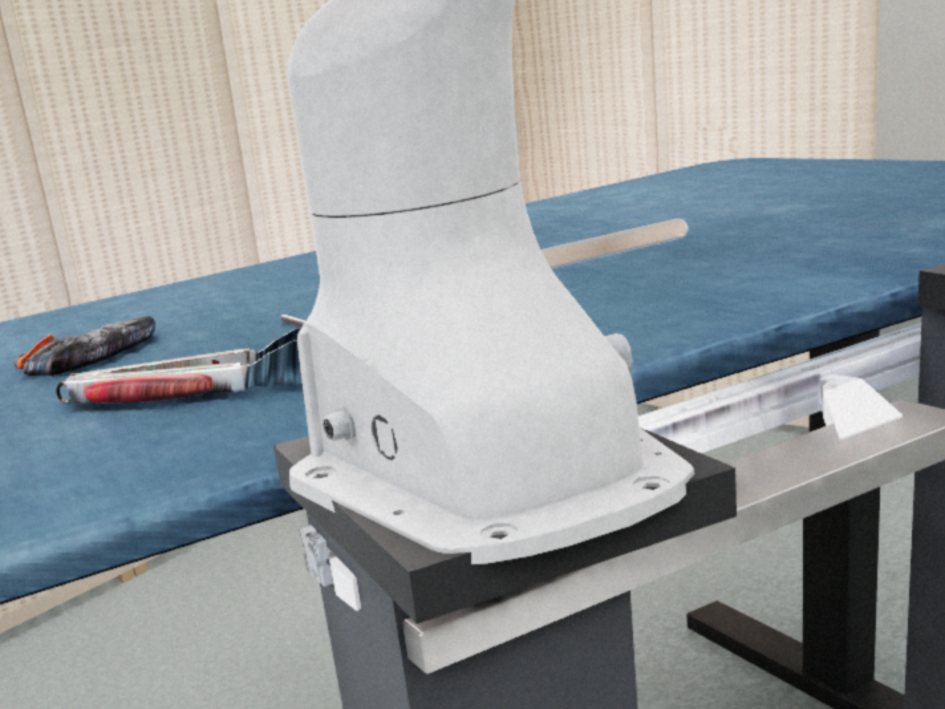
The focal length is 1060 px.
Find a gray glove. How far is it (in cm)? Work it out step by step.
Position in the image: (43, 357)
Edges: (13, 362), (151, 334)
Size in the image = sqrt((151 - 13)^2 + (362 - 334)^2) = 141 px
Physical size: about 13.4 cm
Distance from the camera = focal length * physical size / size in the image = 1060 * 13.4 / 141 = 100.7 cm
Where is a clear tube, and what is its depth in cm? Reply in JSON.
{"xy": [672, 231], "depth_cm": 110.7}
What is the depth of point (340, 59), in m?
0.487
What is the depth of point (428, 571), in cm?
45.8
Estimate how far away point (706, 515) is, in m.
0.506
